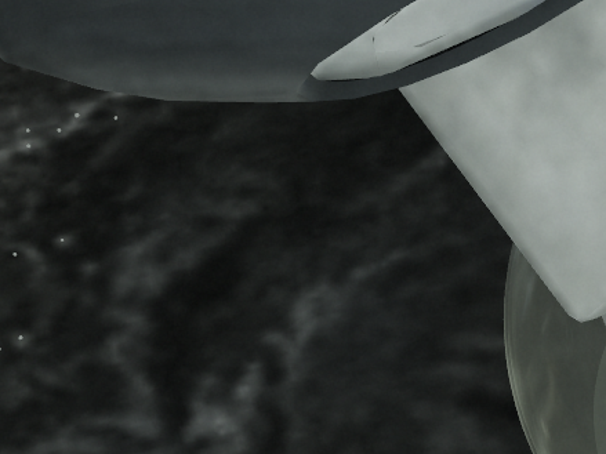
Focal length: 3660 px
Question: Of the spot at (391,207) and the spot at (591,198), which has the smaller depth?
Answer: the spot at (591,198)

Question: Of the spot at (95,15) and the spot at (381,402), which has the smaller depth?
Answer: the spot at (95,15)

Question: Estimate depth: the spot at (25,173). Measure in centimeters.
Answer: 77.2cm

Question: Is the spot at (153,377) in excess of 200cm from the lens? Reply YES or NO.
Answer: NO

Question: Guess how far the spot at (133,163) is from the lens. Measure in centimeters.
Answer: 77.1cm

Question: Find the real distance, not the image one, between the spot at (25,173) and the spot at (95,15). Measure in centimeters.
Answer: 43.5cm

